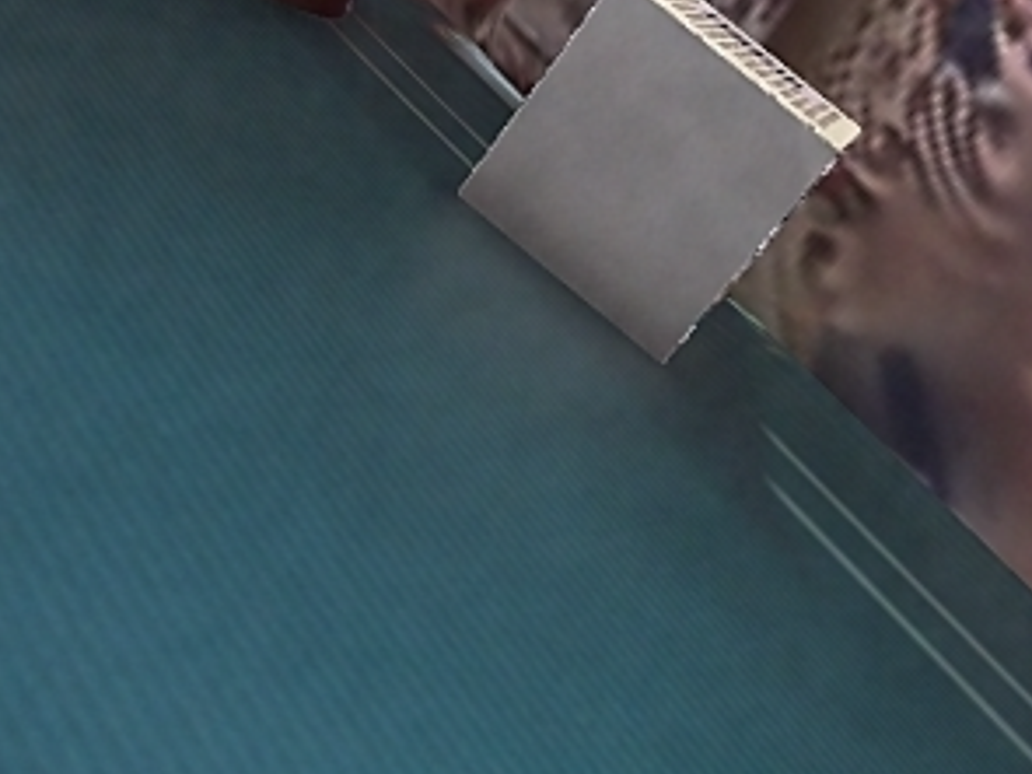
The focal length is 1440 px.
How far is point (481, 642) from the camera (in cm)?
13.4
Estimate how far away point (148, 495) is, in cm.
12.0
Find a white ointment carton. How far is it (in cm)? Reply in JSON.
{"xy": [634, 141], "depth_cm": 22.4}
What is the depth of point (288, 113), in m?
0.21
